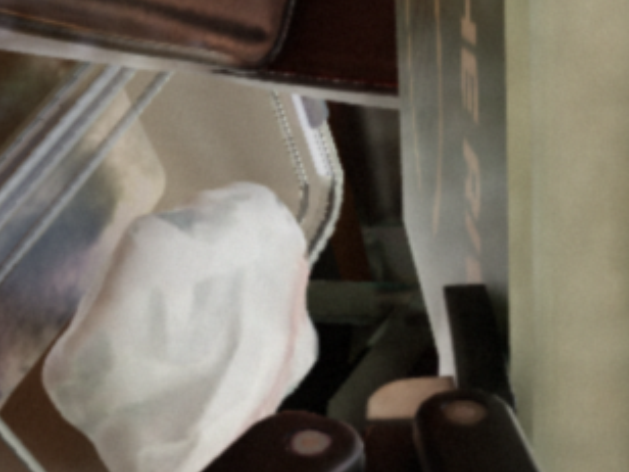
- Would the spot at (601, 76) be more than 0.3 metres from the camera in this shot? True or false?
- false
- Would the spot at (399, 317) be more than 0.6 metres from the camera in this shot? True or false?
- true
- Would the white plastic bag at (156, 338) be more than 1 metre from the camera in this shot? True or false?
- false
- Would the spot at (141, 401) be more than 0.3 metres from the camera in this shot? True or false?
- true
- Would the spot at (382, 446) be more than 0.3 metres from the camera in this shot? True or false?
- false
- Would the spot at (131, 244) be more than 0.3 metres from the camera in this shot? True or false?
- true
